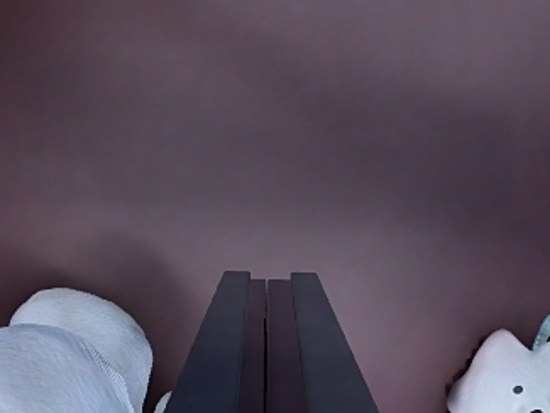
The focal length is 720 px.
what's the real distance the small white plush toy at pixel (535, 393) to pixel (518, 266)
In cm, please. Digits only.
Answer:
5.3
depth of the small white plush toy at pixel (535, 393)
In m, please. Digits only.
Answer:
0.275
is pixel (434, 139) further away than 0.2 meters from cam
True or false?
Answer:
true
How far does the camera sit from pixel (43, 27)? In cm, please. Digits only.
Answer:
29.6
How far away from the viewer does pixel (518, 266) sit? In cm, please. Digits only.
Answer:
29.8
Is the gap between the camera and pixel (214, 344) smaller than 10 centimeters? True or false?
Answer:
true
